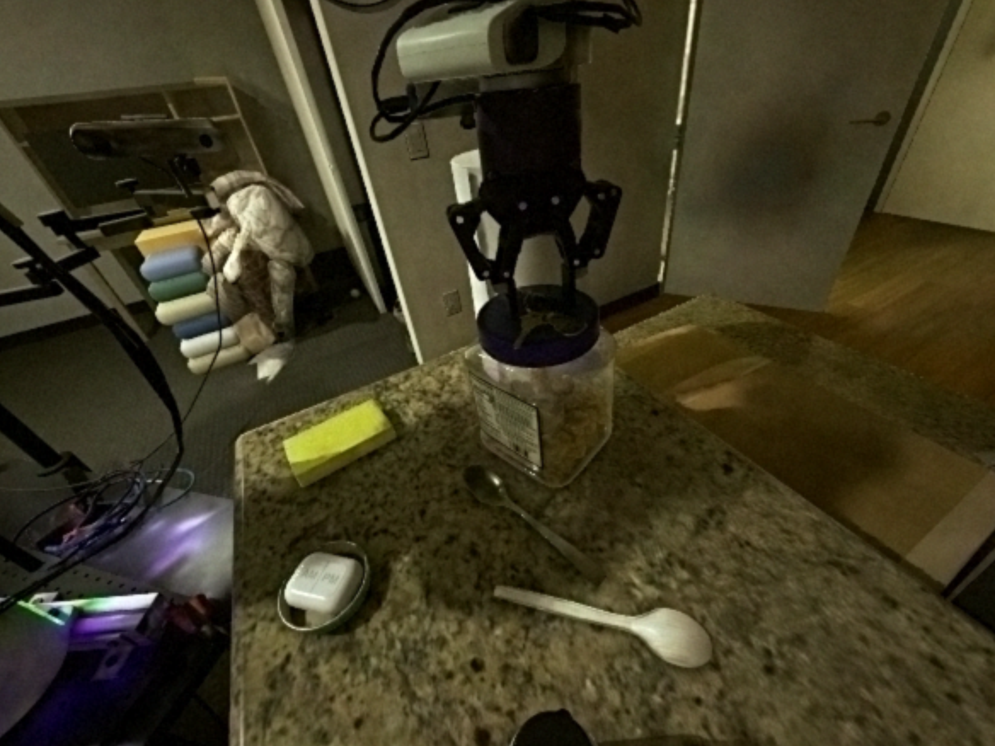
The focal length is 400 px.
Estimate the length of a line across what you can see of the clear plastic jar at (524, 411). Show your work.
Actual size: about 14.2 cm
Endpoints: (477, 415), (611, 404)
Apparent size = sqrt((611 - 477)^2 + (415 - 404)^2) = 134 px
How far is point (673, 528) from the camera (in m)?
0.371
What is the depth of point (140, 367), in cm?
35.0
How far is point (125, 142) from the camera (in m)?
0.575
